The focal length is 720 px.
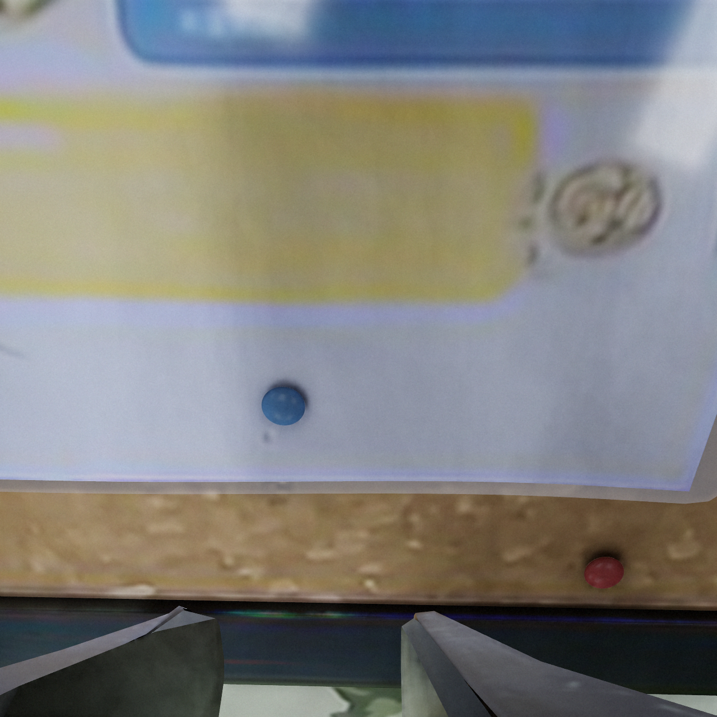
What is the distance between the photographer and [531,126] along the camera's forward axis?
13.6 cm

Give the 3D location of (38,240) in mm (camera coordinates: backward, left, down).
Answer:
(-148, 66, -24)

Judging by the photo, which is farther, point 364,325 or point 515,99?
point 364,325

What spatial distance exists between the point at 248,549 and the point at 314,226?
0.087m

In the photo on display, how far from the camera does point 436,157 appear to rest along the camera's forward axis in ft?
0.455

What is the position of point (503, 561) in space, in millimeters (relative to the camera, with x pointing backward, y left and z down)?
(-184, -37, 52)

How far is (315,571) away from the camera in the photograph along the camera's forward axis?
18.6 centimetres

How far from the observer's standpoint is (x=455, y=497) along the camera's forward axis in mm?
175

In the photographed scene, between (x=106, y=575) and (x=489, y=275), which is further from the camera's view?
(x=106, y=575)

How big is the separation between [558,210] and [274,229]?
5.7 centimetres

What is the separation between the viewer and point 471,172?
0.140 metres

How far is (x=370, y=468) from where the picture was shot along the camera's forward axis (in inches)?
6.70

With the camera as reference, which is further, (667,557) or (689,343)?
(667,557)

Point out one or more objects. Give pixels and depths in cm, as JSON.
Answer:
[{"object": "blue thumbtack", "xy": [282, 404], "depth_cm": 16.0}, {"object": "red thumbtack", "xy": [593, 573], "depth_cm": 18.0}]

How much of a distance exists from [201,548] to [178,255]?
0.258 ft

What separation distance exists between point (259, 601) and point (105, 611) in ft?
0.132

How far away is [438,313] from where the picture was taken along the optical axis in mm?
153

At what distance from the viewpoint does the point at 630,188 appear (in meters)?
0.140
